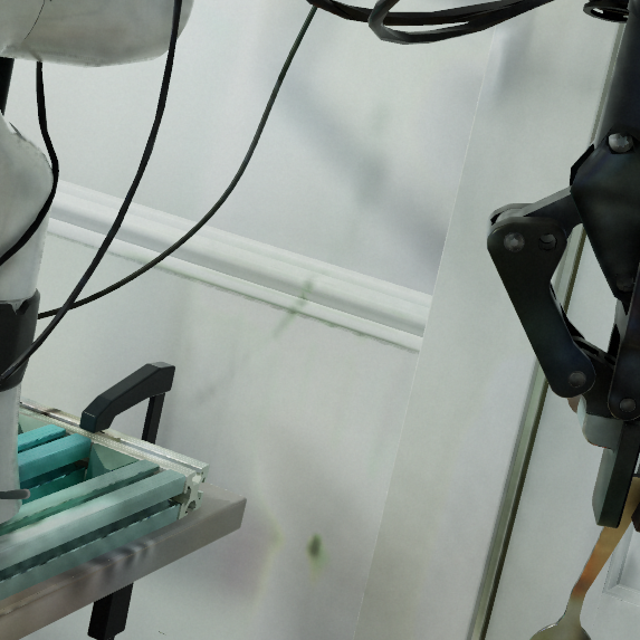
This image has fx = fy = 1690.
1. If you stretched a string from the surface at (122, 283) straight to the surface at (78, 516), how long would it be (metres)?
I get 0.39 meters.
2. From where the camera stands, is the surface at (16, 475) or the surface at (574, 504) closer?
The surface at (16, 475) is nearer.
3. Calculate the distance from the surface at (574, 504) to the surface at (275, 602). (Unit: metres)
approx 0.36 meters
